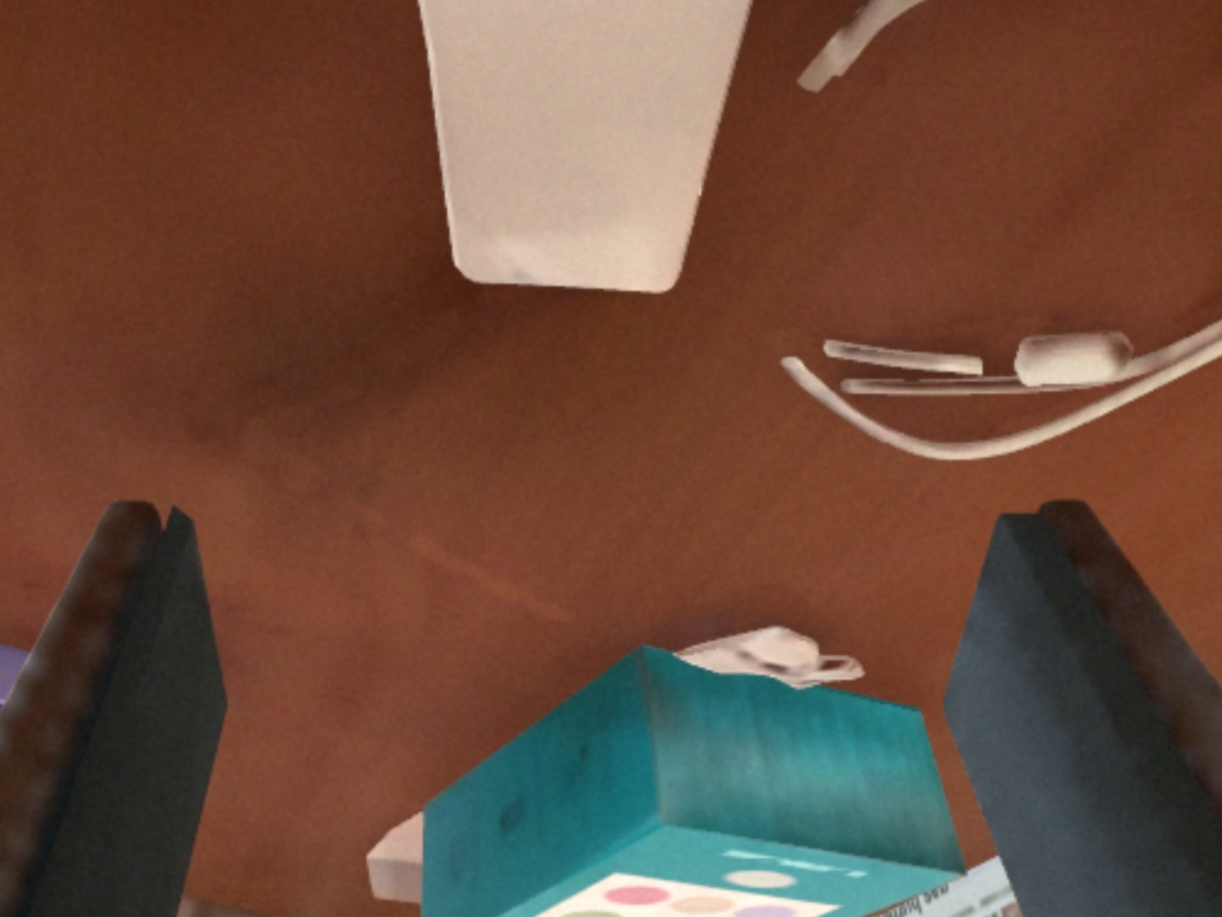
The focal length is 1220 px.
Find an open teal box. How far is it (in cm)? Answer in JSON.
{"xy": [600, 852], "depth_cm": 29.6}
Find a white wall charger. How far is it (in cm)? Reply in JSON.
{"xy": [612, 99], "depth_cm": 14.1}
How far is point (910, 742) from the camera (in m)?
0.330
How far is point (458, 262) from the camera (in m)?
0.162
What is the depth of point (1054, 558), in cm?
8.7
